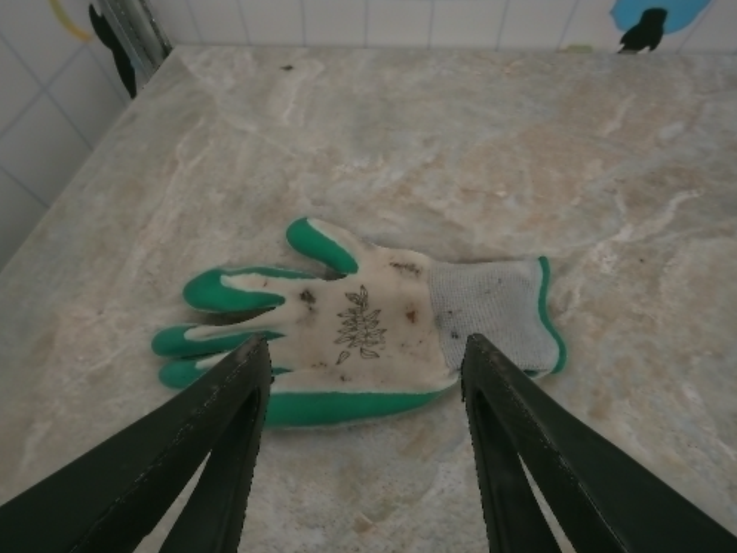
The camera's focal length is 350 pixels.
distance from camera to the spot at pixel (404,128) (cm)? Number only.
31.0
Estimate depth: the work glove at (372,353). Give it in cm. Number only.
18.7
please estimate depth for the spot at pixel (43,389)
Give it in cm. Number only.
20.0
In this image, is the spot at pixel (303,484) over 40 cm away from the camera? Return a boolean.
false
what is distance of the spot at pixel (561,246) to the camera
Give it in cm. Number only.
23.8
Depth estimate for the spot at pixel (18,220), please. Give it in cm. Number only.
30.9
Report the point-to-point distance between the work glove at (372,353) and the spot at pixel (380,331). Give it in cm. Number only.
1.4
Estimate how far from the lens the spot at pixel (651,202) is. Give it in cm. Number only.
25.5
